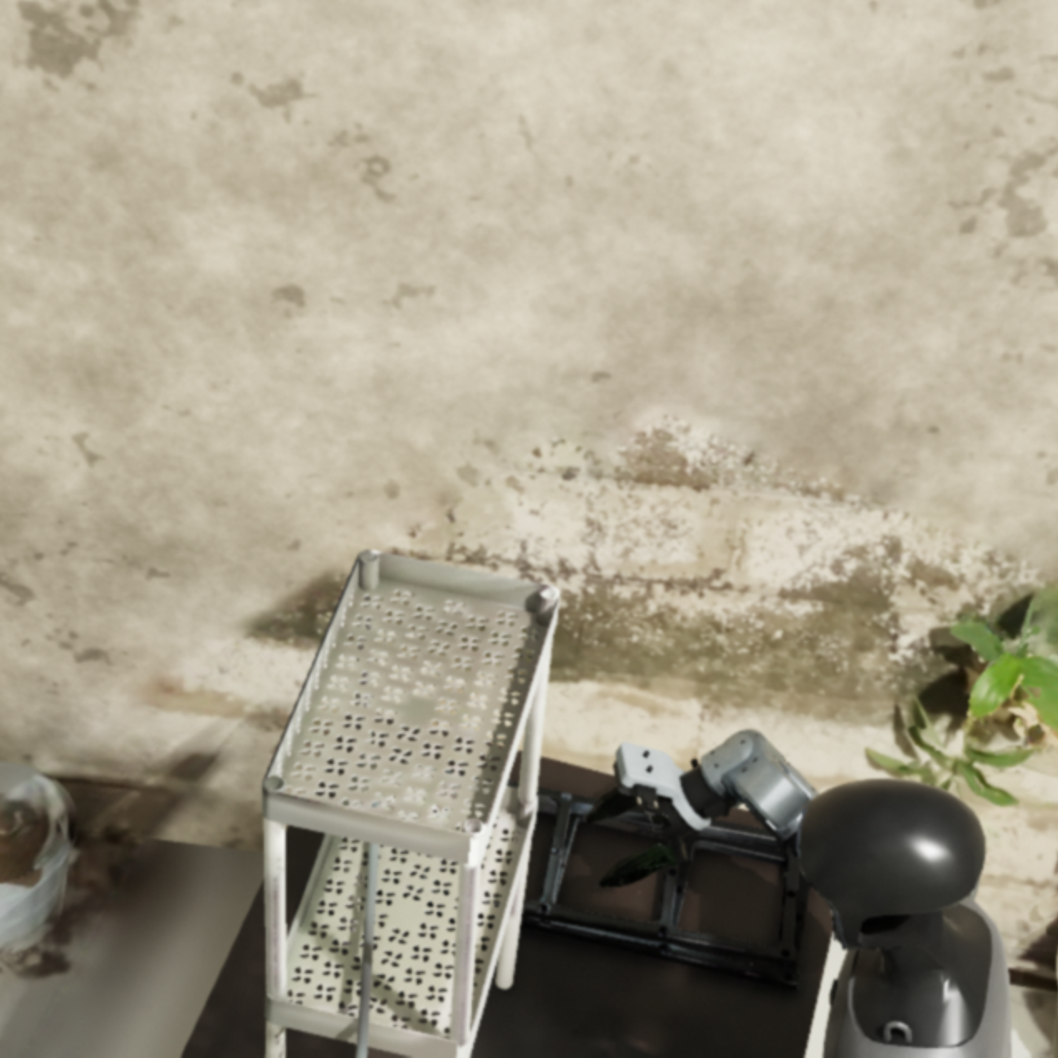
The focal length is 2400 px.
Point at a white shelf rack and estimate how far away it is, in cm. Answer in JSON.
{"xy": [434, 832], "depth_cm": 184.4}
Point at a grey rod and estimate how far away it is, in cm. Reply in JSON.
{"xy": [372, 857], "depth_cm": 217.3}
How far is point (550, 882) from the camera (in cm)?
247.6
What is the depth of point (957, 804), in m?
1.84
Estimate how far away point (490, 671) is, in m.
2.02
